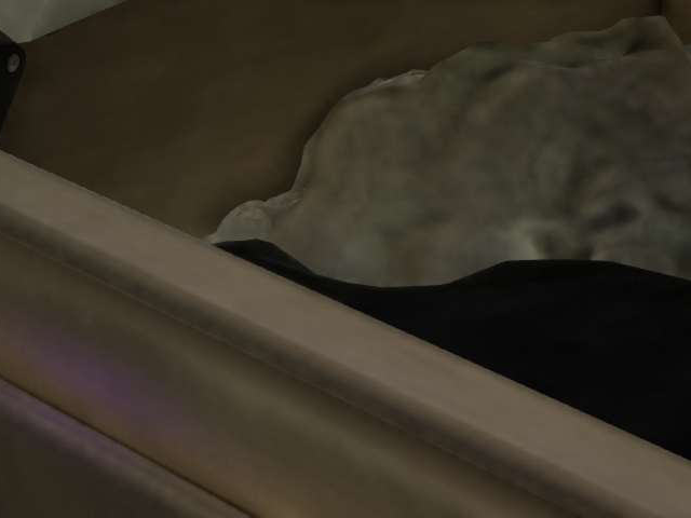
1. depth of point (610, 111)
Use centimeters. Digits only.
100.1
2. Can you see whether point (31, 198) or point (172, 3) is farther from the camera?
point (172, 3)
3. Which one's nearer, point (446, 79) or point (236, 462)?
point (236, 462)
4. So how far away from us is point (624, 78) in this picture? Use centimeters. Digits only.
101.8
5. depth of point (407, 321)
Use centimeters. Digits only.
84.3
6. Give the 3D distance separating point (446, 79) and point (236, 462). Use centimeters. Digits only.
46.9
